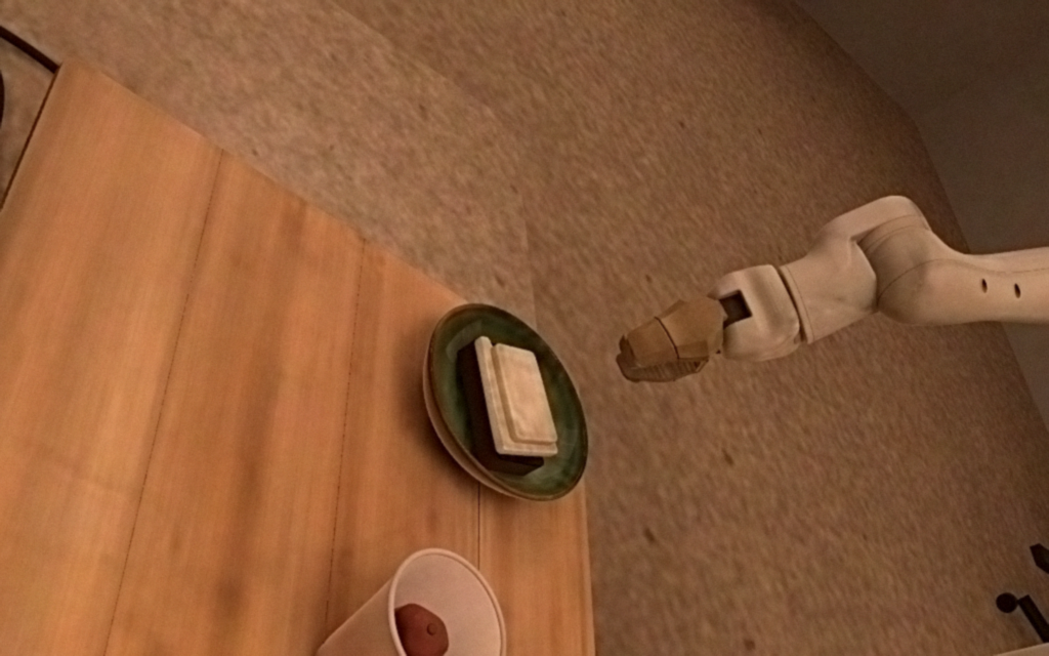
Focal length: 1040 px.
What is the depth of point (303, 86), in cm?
183.7
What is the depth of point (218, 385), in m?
0.807
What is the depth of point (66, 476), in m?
0.682
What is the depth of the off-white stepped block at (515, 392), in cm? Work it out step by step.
Actual size ≈ 10.7 cm
Edge pixels: (506, 345), (528, 455)
Apparent size = sqrt((528 - 506)^2 + (455 - 345)^2) = 112 px
Distance from the camera = focal length * actual size / apparent size = 1040 * 10.7 / 112 = 99.4 cm
